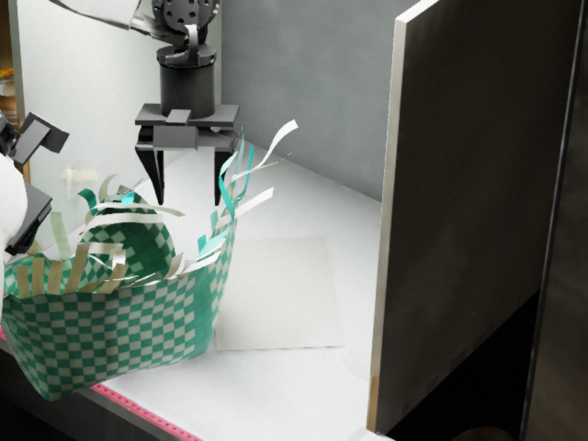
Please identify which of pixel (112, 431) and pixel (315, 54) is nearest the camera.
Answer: pixel (315, 54)
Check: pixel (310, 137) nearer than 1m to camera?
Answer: no
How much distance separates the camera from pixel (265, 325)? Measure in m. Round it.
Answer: 2.1m
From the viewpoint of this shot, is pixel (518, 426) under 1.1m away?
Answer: no
